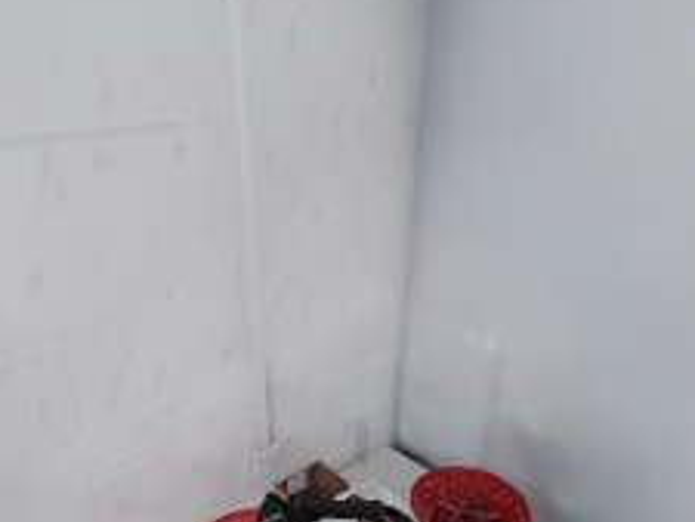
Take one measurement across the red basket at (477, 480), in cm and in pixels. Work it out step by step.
Physical size ≈ 35.8 cm
Edge pixels: (413, 514), (530, 514)
Apparent size = 530 - 413 = 117 px
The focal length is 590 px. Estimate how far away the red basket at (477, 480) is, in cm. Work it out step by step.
Depth = focal length × physical size / apparent size = 590 × 35.8 / 117 = 180.5 cm
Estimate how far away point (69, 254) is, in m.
1.25
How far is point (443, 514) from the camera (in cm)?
189.4
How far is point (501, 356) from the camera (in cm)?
183.5
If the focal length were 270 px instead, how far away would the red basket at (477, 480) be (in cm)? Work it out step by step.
Depth = focal length × physical size / apparent size = 270 × 35.8 / 117 = 82.6 cm
